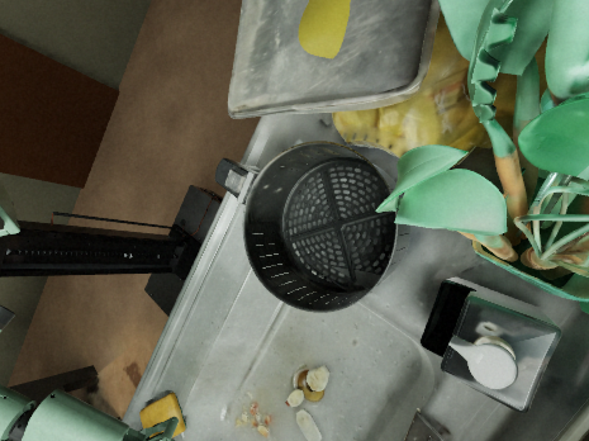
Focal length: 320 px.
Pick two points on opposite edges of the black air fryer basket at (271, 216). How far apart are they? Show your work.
True size ≈ 22.3 cm
Edge pixels: (291, 147), (355, 303)
Size in pixels = √((355 − 291)² + (303 − 147)²) = 169 px
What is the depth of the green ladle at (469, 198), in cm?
13.6
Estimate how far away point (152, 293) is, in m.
1.414
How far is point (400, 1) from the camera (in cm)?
37.5
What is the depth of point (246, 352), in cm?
67.7
